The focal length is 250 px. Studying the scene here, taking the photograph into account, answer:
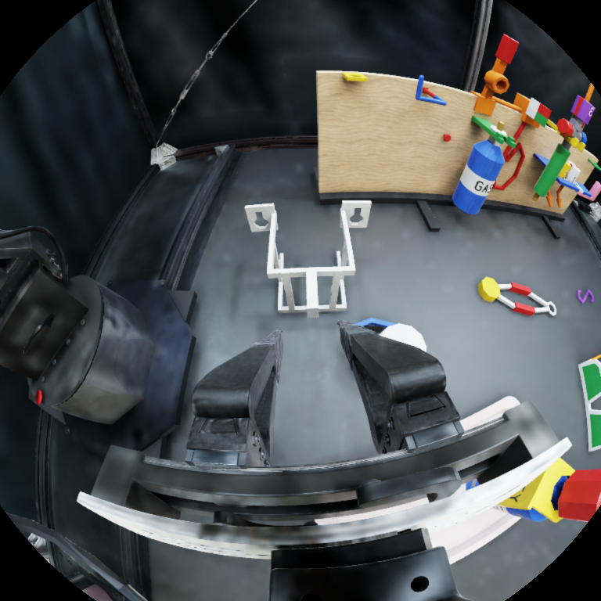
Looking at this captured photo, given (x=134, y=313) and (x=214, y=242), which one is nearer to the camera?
(x=134, y=313)

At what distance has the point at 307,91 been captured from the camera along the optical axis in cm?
32.3

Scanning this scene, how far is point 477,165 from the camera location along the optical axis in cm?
21.5

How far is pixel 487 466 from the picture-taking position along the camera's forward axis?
0.201ft

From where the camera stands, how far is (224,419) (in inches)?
2.80

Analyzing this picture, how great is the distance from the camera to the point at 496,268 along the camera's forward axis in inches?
10.46

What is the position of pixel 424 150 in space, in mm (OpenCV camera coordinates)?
(160, -193, 255)

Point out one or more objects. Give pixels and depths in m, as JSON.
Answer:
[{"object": "gas cylinder", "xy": [486, 152], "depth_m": 0.197}, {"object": "torch", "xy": [550, 173], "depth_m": 0.170}]

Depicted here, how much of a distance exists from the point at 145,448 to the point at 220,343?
0.427ft

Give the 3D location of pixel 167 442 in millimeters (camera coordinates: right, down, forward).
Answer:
(-129, 138, 192)

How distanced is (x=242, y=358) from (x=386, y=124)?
28.8cm

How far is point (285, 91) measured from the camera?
324mm

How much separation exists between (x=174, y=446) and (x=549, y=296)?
0.51 m

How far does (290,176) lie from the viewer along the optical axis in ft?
1.20

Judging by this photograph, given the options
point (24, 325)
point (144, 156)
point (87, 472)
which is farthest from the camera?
point (144, 156)

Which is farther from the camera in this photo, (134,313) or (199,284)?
(199,284)

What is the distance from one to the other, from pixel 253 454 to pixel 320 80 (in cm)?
29.6

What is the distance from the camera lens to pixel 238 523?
0.181 ft
